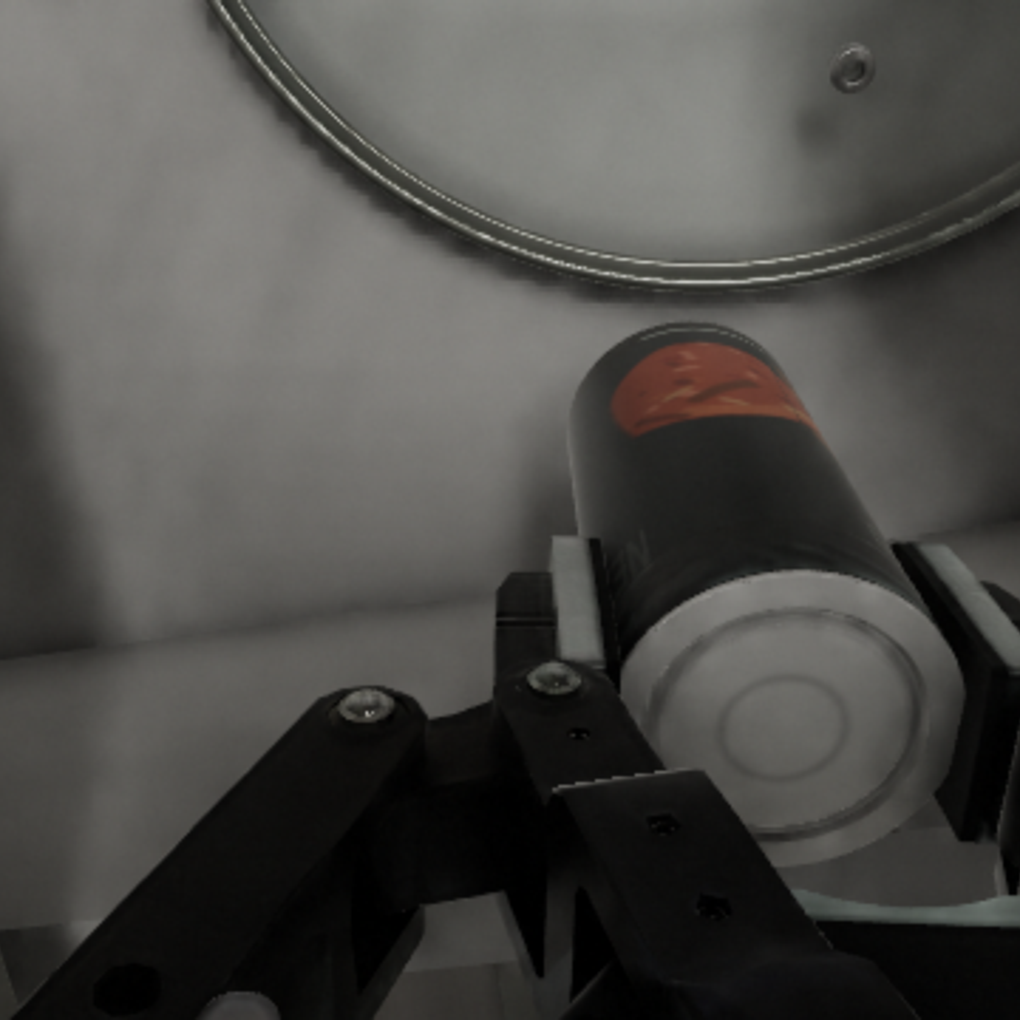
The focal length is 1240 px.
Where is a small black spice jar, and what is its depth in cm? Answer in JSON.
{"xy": [650, 485], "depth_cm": 16.0}
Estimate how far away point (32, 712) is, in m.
0.287
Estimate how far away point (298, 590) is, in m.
0.312
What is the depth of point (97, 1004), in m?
0.086
